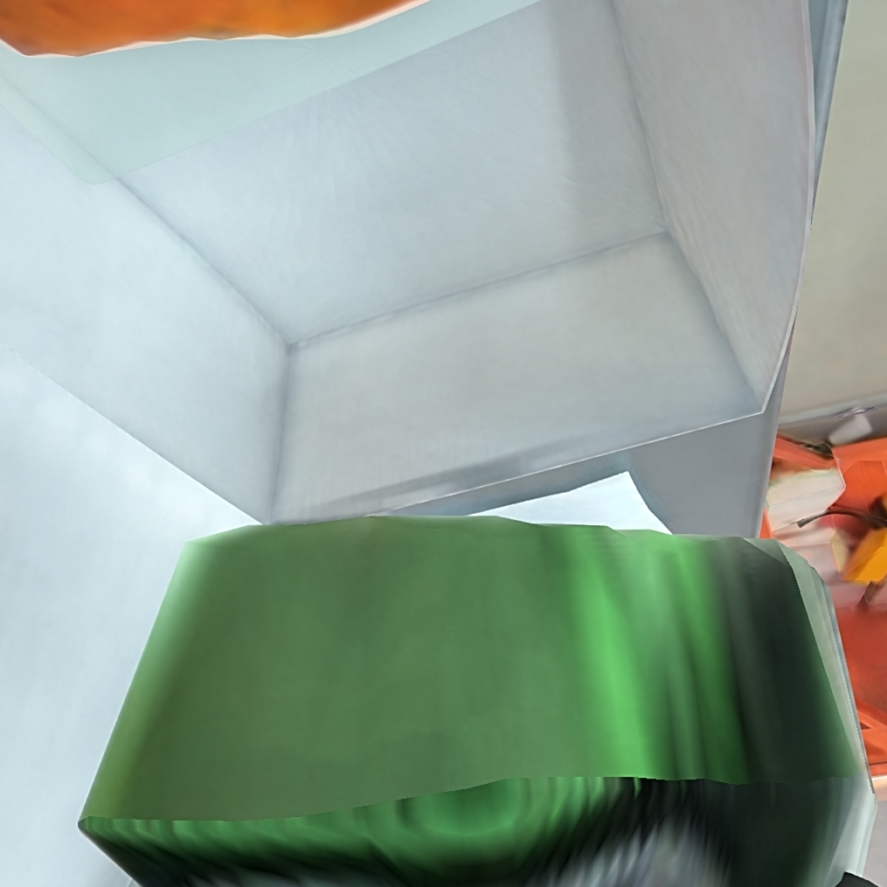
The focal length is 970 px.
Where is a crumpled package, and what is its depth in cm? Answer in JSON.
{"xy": [418, 722], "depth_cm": 9.2}
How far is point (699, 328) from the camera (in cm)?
21.5
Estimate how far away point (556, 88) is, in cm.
17.4
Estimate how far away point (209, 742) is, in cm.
9.5
